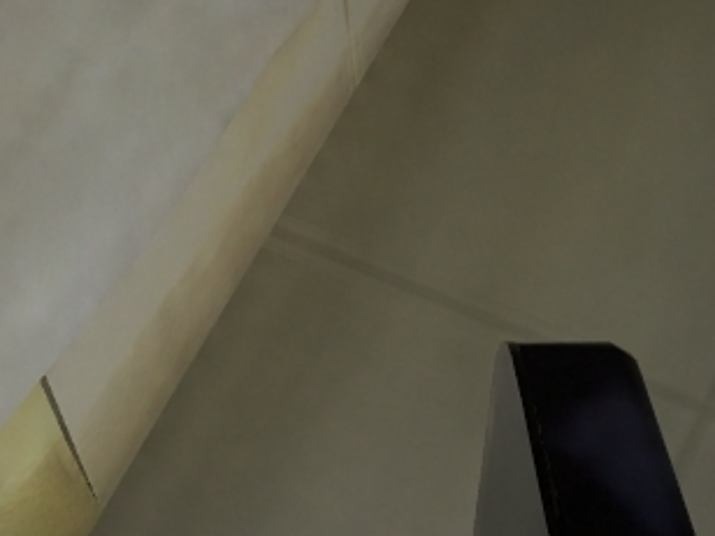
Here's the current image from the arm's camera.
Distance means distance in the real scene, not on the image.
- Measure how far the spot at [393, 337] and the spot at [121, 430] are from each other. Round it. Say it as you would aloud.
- six centimetres
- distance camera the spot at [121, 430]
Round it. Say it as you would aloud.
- thirty-eight centimetres
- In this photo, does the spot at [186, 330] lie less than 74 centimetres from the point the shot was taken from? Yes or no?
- yes
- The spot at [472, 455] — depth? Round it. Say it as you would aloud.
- thirty-nine centimetres
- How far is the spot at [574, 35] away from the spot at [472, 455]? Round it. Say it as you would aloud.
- ten centimetres
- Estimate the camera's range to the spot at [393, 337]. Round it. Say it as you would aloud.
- forty centimetres
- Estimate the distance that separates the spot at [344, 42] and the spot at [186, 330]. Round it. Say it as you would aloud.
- seven centimetres
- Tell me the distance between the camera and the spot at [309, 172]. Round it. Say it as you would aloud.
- forty-two centimetres
